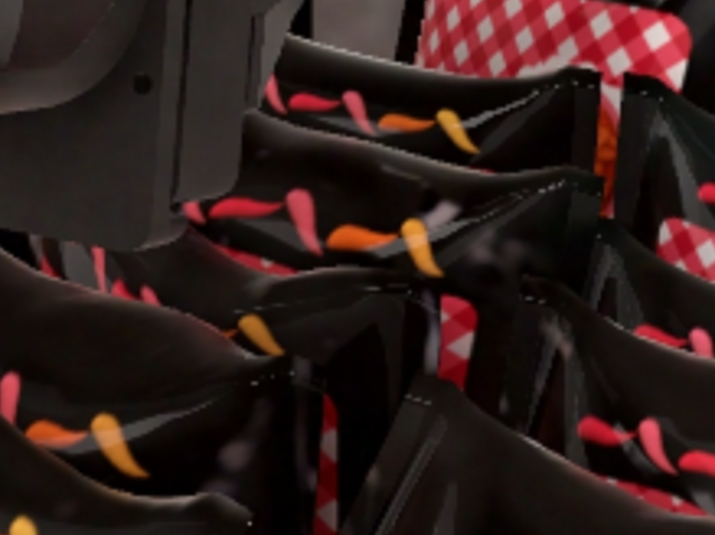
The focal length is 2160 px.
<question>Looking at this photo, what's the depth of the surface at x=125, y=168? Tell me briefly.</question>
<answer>Roughly 39.3 cm from the viewpoint.</answer>
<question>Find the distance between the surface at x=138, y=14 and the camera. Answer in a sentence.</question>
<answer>It's roughly 38.6 cm from the lens.</answer>
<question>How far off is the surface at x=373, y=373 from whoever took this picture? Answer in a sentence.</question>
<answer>Its depth is about 49.4 cm.</answer>
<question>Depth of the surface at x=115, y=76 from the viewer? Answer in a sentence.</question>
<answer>Its depth is about 39.1 cm.</answer>
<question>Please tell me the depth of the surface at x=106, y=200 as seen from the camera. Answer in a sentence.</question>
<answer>Its depth is about 39.6 cm.</answer>
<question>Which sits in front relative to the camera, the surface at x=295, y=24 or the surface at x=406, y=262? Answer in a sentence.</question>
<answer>The closer one is the surface at x=406, y=262.</answer>
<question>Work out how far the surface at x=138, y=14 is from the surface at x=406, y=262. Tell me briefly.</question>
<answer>~14.5 cm</answer>
